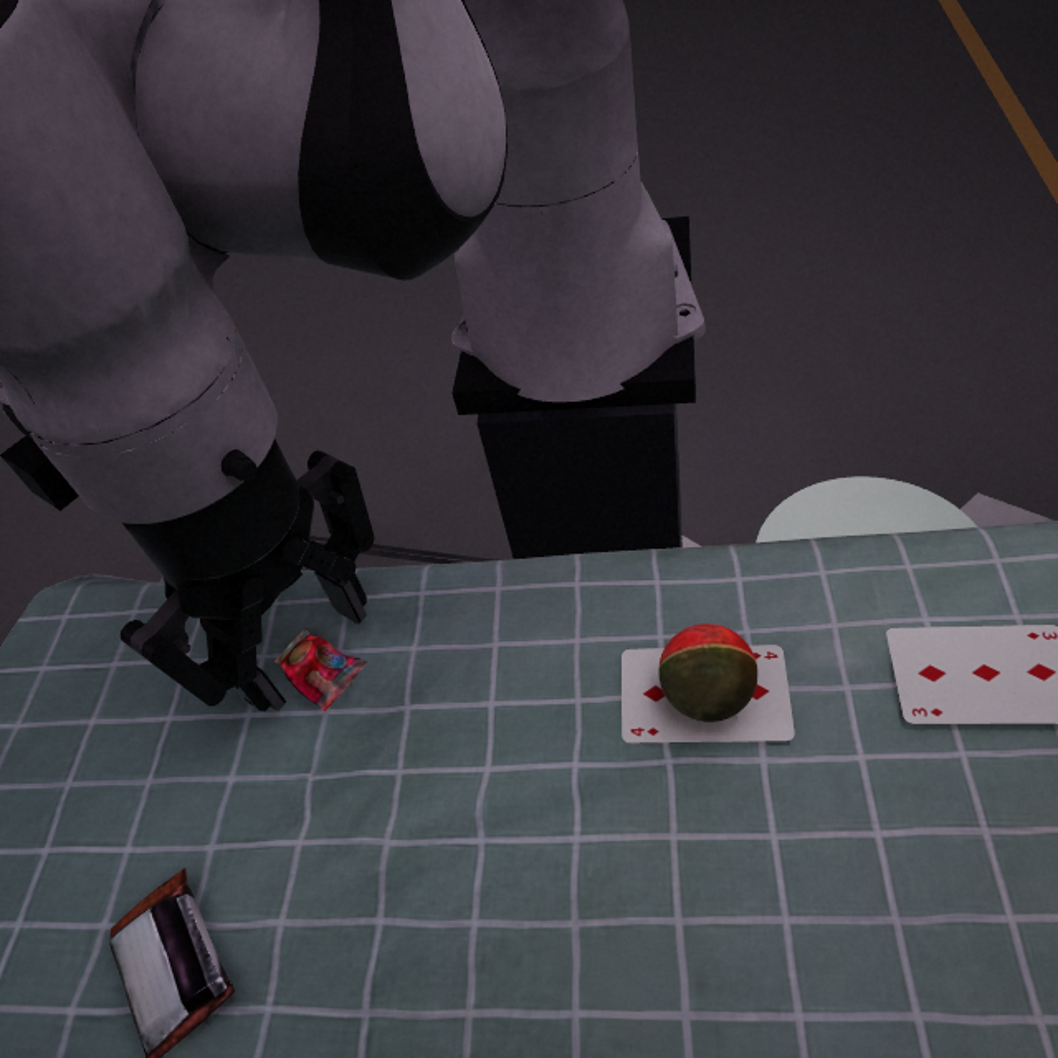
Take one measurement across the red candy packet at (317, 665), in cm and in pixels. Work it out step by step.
Physical size ≈ 3.1 cm
Endpoints: (297, 689), (333, 647)
Size in pixels = √((333 − 297)² + (689 − 647)²) = 55 px
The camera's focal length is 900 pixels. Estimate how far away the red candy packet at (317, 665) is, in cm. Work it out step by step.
Depth = focal length × physical size / size in pixels = 900 × 3.1 / 55 = 50.7 cm
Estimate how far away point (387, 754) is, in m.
0.484
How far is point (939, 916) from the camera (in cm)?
39.3
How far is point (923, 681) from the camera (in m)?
0.459
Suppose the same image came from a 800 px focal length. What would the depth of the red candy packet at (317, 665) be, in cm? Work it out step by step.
Depth = focal length × physical size / size in pixels = 800 × 3.1 / 55 = 45.1 cm
